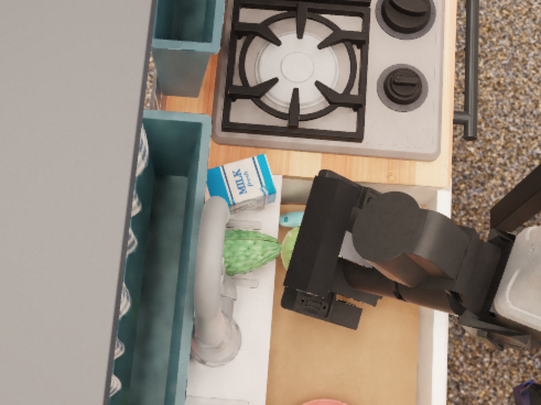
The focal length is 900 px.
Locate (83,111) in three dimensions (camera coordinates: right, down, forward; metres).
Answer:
(-0.063, -0.031, 0.301)

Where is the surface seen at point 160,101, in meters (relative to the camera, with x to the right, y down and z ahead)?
(-0.099, -0.091, 0.804)

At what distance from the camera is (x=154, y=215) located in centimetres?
77.9

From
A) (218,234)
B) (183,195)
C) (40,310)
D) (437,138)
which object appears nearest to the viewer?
(40,310)

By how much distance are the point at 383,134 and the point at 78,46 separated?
566mm

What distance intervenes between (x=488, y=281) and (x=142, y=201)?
0.28m

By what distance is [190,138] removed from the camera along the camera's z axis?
2.294 feet

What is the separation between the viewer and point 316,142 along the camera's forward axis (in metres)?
0.84

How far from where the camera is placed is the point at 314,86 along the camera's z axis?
84.9cm

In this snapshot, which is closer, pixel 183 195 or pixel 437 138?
pixel 183 195

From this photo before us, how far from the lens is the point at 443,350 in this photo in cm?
81.9

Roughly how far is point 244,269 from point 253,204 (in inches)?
2.48

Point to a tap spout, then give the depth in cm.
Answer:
(205, 317), 61.6 cm

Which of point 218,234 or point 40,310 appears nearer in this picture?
point 40,310

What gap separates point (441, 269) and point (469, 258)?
35 mm

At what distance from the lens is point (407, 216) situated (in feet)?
2.13

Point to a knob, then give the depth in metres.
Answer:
[399,4], 0.856 metres

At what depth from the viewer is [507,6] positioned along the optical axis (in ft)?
4.87

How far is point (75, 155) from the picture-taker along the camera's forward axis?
297 mm
